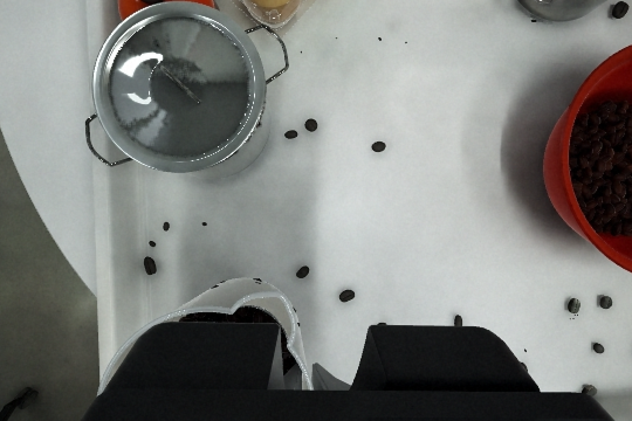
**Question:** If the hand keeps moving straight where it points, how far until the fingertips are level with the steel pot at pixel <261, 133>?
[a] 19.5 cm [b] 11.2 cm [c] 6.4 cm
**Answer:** [b] 11.2 cm

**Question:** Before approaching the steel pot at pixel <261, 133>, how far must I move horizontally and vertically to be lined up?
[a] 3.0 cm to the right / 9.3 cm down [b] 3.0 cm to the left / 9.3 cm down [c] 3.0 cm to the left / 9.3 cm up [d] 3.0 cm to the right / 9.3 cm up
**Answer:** [c] 3.0 cm to the left / 9.3 cm up

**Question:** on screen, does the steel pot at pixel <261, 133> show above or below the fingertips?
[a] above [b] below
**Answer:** [a] above

